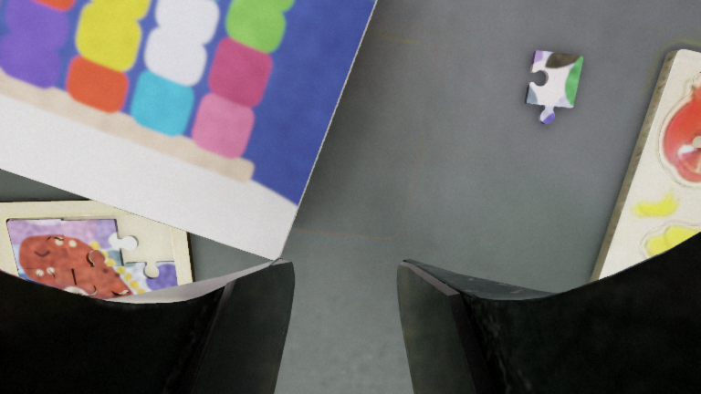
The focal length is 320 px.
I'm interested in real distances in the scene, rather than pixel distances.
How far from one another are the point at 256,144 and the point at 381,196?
0.092 m

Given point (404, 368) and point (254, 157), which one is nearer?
point (254, 157)

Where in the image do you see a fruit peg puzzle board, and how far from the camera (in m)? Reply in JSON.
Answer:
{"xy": [661, 206], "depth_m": 0.208}

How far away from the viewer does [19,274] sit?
19.1cm

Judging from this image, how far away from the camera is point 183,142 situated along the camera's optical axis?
5.20 inches

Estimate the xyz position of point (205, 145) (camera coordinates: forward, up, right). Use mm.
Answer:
(133, 21, -60)

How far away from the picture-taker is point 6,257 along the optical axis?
0.620 ft

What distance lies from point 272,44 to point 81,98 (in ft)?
0.254

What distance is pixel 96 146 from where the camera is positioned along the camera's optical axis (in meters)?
0.130

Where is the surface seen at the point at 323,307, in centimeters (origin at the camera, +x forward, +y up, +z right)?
(21.5, -7.4, -1.8)

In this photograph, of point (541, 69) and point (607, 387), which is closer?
point (607, 387)

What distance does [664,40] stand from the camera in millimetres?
193

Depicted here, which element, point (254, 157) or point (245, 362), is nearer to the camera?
point (245, 362)

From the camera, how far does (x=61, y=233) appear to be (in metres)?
0.188

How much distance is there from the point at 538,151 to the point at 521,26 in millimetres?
74

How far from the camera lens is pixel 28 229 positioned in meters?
0.186

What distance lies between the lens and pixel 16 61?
0.122 m

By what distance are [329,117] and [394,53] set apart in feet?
0.257
